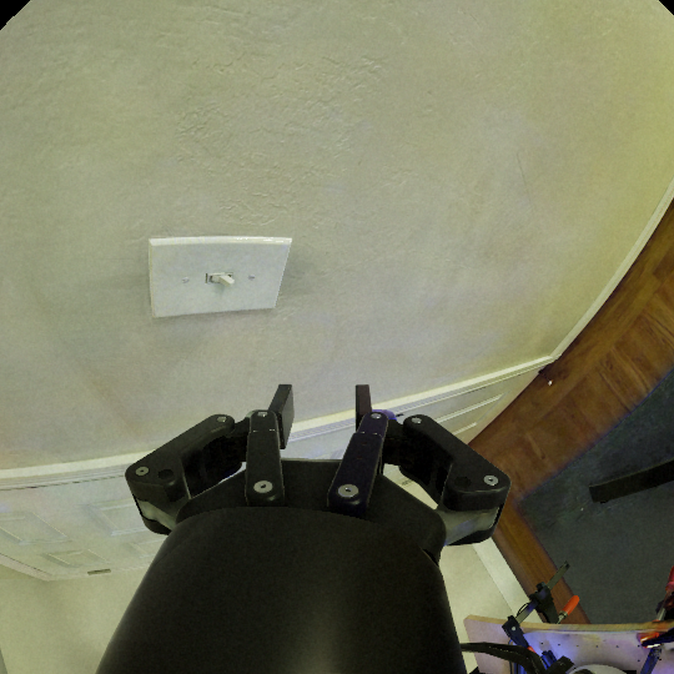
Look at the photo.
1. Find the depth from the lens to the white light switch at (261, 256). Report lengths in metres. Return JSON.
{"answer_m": 0.278}
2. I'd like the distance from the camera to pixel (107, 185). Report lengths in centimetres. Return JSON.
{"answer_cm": 17.5}
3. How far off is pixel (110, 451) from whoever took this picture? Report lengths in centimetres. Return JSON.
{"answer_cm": 36.8}
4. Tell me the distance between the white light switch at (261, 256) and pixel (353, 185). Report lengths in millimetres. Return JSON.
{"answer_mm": 103}
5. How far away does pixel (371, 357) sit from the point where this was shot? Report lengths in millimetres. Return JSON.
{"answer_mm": 490}
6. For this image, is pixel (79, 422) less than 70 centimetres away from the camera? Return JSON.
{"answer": true}
